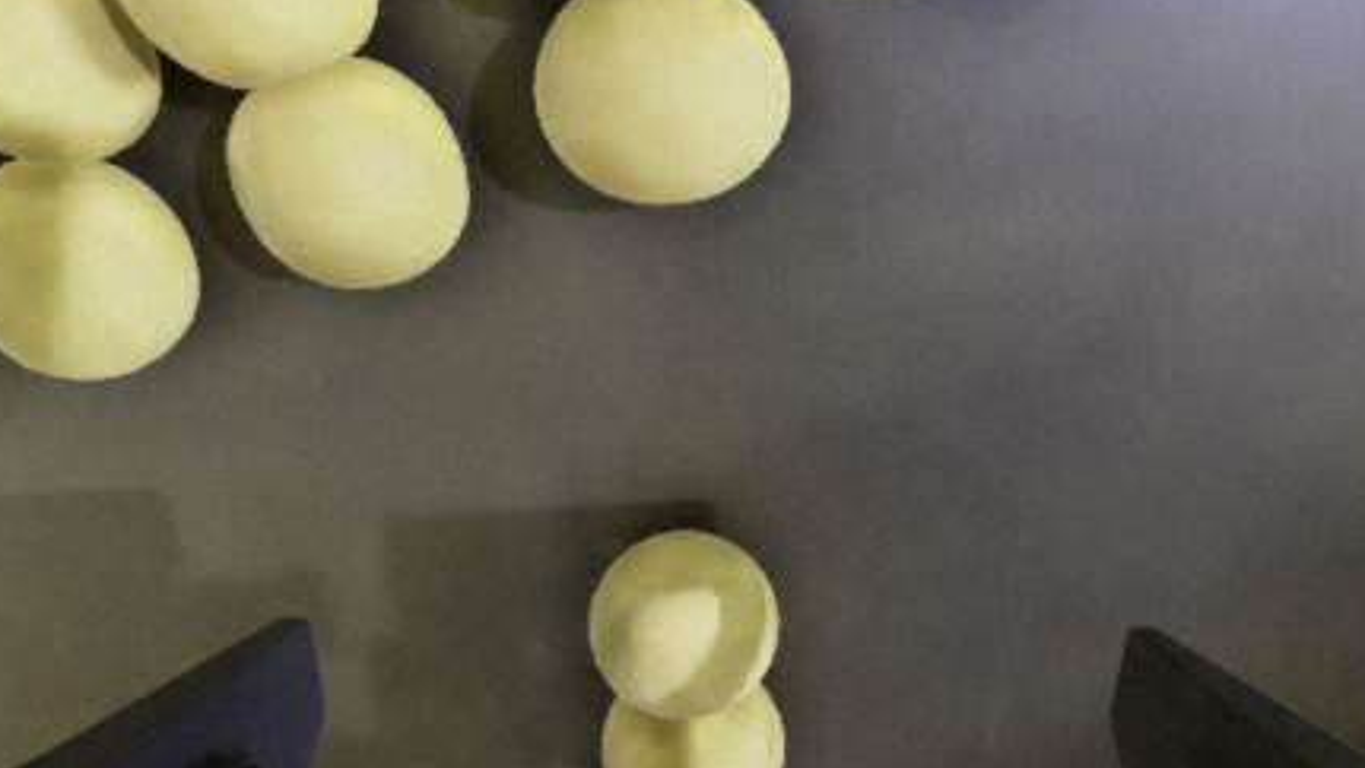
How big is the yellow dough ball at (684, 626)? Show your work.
Actual span ≈ 3.1 cm
Opposite edges: (684, 530), (684, 720)
Apparent span = 720 − 530 = 190 px
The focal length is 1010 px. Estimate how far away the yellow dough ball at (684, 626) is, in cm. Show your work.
Distance = focal length × actual span / apparent span = 1010 × 3.1 / 190 = 16.5 cm
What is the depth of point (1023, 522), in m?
0.181
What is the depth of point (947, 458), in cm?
17.5
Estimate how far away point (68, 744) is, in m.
0.079
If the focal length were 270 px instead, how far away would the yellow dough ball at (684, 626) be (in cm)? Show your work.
Distance = focal length × actual span / apparent span = 270 × 3.1 / 190 = 4.4 cm
